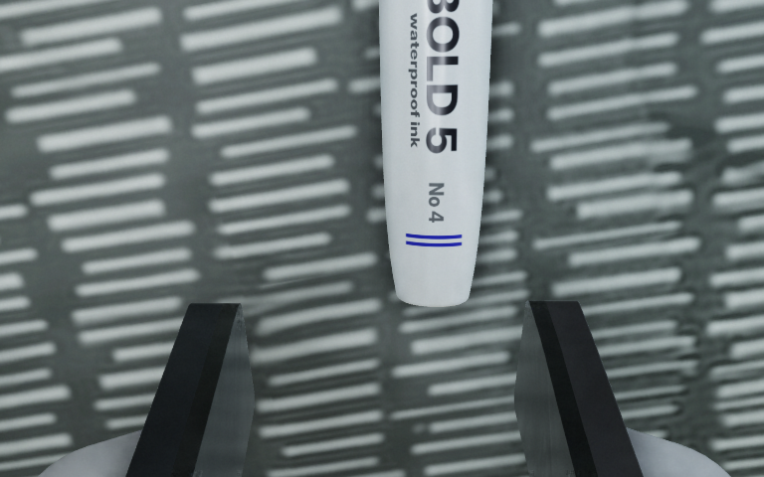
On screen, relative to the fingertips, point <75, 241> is higher.
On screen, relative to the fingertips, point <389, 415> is lower.
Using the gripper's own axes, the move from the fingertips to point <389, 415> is 0.001 m right, 0.044 m down and 0.029 m forward.
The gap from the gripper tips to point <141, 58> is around 0.076 m.
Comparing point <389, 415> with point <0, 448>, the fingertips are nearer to point <389, 415>.
